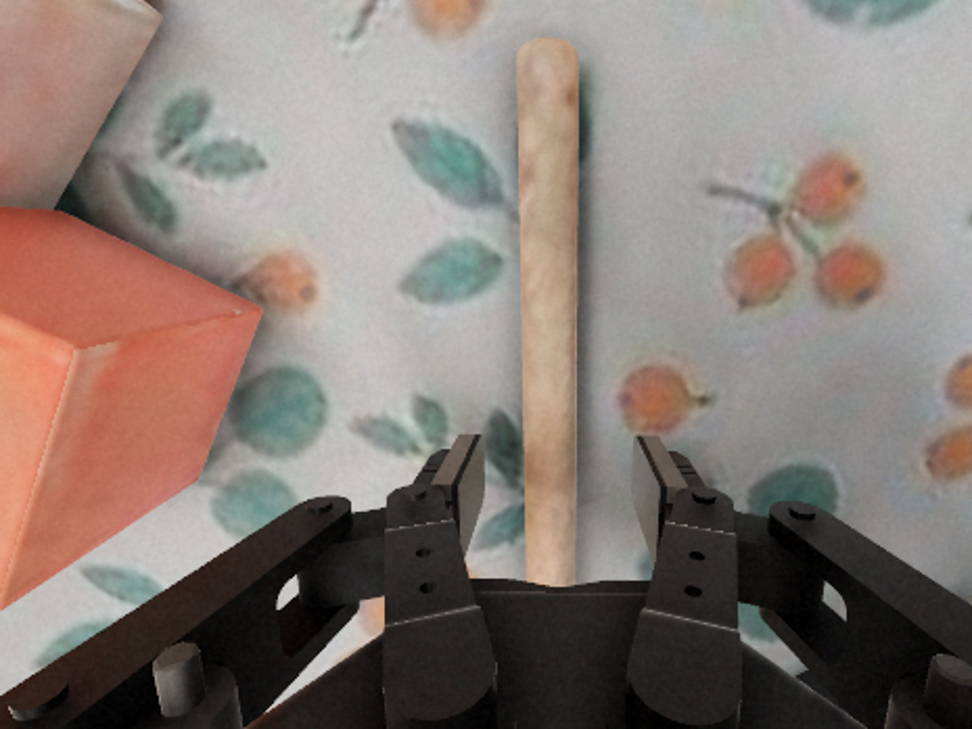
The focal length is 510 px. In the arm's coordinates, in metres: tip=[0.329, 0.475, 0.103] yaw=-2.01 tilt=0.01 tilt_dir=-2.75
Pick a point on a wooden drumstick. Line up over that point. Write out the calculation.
Wooden drumstick: at (540, 266)
Where the gripper would land: (557, 459)
Gap right in the image ≈ -0.006 m
Gap up in the image ≈ 0.059 m
Image right, in the arm's axes = (cos(yaw), sin(yaw)) = (cos(-2.01), sin(-2.01)) = (-0.425, -0.905)
Image up, in the arm's axes = (-sin(yaw), cos(yaw)) = (0.905, -0.425)
Move = gap right × image right + gap up × image up = -0.006 × (-0.425, -0.905) + 0.059 × (0.905, -0.425) = (0.056, -0.020) m
New position = tip + move = (0.329, 0.475) + (0.056, -0.020) = (0.385, 0.455) m
Distance to move = √(0.056² + (-0.020)²) = 0.059 m
Already lined up (within 0.02 m)? 0.059 ≥ 0.02, so no
